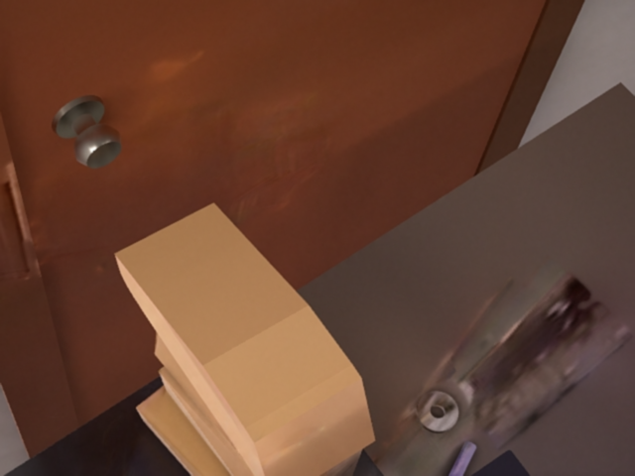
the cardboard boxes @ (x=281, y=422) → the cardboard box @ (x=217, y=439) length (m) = 0.19
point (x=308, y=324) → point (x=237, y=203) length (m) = 0.61
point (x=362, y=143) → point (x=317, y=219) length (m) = 0.18
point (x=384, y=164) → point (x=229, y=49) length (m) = 0.57
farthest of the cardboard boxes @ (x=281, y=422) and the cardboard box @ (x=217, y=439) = cardboard box
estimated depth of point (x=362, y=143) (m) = 1.71
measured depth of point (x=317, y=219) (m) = 1.84
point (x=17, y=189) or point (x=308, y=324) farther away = point (x=17, y=189)
